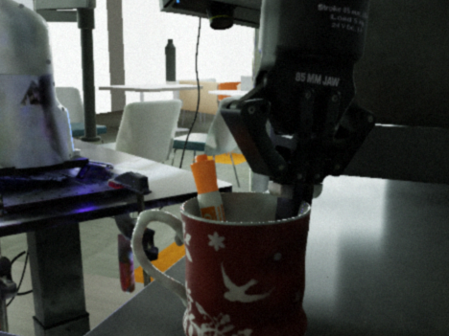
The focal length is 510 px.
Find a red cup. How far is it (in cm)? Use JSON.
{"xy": [234, 287], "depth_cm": 32.6}
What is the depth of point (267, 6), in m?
0.339
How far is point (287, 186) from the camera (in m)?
0.363
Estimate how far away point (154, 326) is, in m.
0.398
